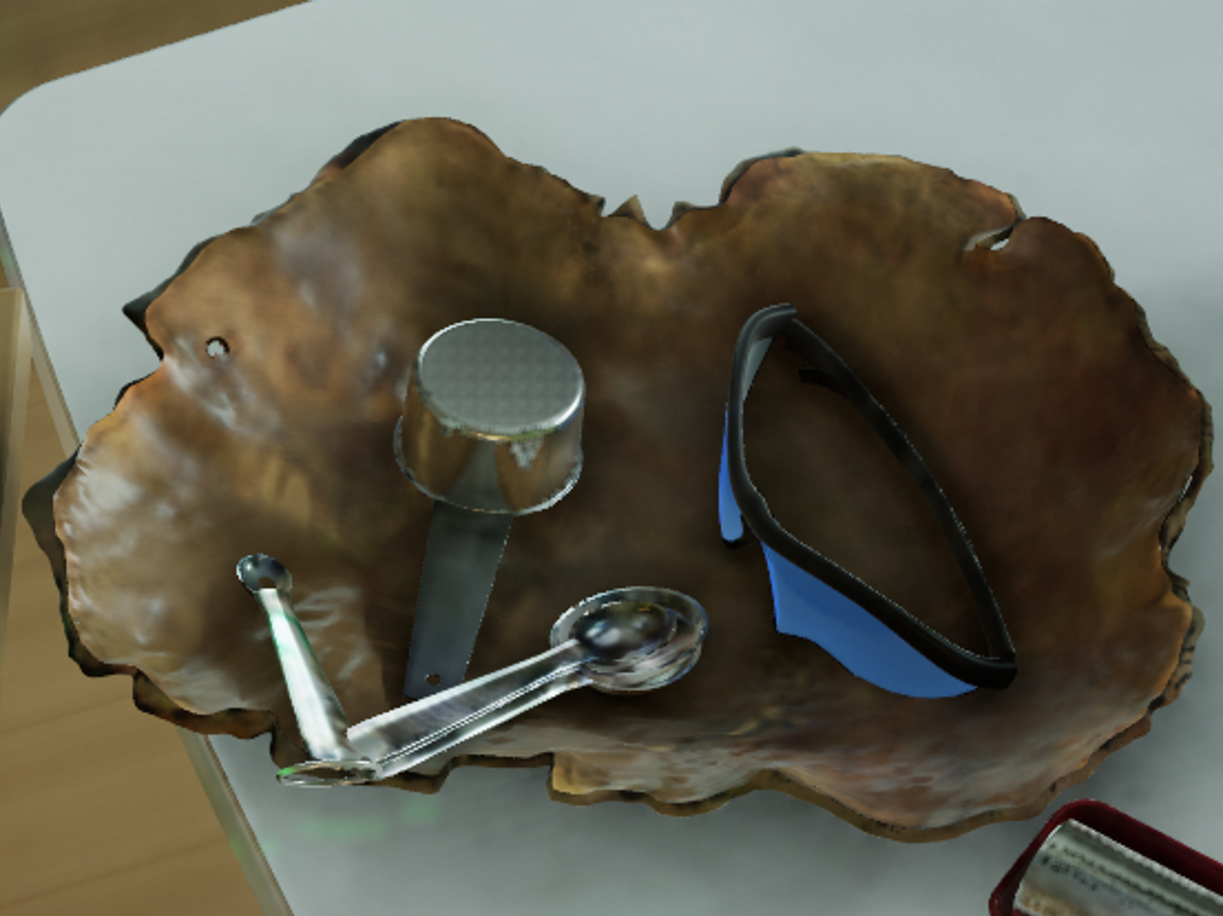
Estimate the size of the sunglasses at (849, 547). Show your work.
Actual size ≈ 11.4 cm
Opposite edges: (734, 347), (936, 696)
Size in pixels = sqrt((936 - 734)^2 + (696 - 347)^2) = 403 px
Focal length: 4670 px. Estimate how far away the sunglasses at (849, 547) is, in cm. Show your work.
Distance from the camera = focal length * actual size / size in pixels = 4670 * 11.4 / 403 = 132.1 cm
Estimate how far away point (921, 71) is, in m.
1.417
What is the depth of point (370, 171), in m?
1.328
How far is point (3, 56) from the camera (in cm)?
246.7
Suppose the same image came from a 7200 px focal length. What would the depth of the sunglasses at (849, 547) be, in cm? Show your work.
Distance from the camera = focal length * actual size / size in pixels = 7200 * 11.4 / 403 = 203.7 cm
